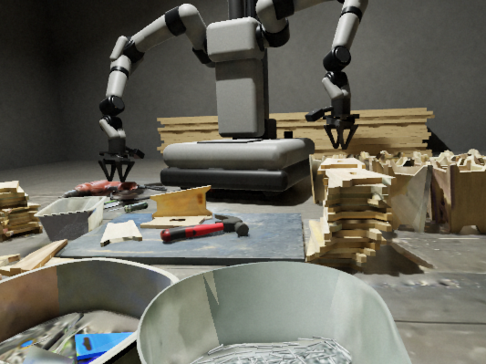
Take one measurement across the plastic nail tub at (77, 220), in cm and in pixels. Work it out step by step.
Physical size ≈ 16.6 cm
Edges: (45, 230), (106, 198)
Apparent size = √((106 - 45)² + (230 - 198)²) = 69 px
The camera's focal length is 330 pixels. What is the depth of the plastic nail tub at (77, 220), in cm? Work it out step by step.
Distance = focal length × physical size / apparent size = 330 × 16.6 / 69 = 79.4 cm
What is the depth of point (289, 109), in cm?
282.9
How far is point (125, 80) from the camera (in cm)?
120.5
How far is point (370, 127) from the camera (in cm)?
249.4
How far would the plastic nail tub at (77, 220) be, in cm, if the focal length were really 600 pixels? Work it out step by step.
Distance = focal length × physical size / apparent size = 600 × 16.6 / 69 = 144.3 cm
